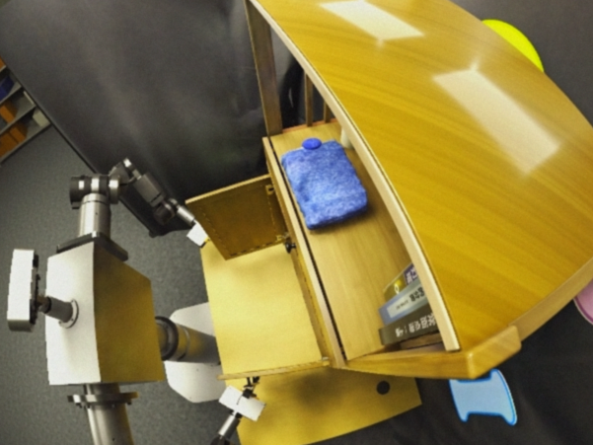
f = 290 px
[request] In this picture, how far from the camera is the blue rectangular cloth at (334, 197)? (Unit: centimetres) Digits only.
[reply] 54.9
[request] Which is at less depth: pixel (333, 96) or the wooden cabinet at (529, 217)?
[reply] wooden cabinet at (529, 217)
[request] Answer this for the image: pixel (401, 194) closer to the camera than the dark book at (403, 326)?
[reply] Yes
[request] Depth reading at pixel (403, 406)? (Unit: centimetres) Digits only.
[reply] 99.0
[request] Let me know the depth of pixel (376, 367). (Unit: centimetres) Digits only.
[reply] 27.3
[request] Is pixel (393, 185) nearer to the camera than pixel (334, 74), or the other way round?
[reply] pixel (393, 185)
[request] How far off is pixel (249, 258) from whoever took this picture? (Unit: centimetres) Digits only.
[reply] 132.5
